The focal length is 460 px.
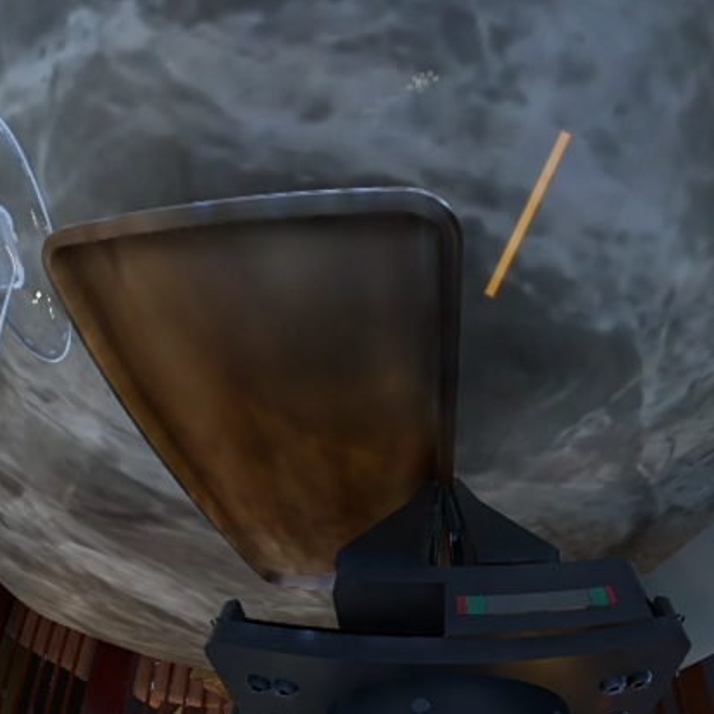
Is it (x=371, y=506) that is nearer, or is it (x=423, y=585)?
(x=423, y=585)

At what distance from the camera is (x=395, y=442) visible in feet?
0.511

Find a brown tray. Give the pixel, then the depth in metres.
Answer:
(192, 318), 0.127 metres

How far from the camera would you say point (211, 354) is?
5.39 inches

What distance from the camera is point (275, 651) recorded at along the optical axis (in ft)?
0.251

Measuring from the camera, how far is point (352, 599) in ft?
0.311

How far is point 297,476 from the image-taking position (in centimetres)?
18.0

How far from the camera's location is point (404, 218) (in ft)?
0.322

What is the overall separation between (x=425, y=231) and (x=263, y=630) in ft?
0.301

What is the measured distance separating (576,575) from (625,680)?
0.088ft

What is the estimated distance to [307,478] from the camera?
0.592 feet

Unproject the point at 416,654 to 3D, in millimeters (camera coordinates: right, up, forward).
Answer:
(9, -56, 74)

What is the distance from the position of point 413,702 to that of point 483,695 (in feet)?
0.043

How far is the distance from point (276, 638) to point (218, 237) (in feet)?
0.296

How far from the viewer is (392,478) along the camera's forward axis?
6.81 inches

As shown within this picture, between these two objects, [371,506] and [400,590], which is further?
[371,506]

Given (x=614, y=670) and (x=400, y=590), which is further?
(x=400, y=590)

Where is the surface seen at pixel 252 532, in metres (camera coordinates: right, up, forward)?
(-0.057, -0.091, 0.228)
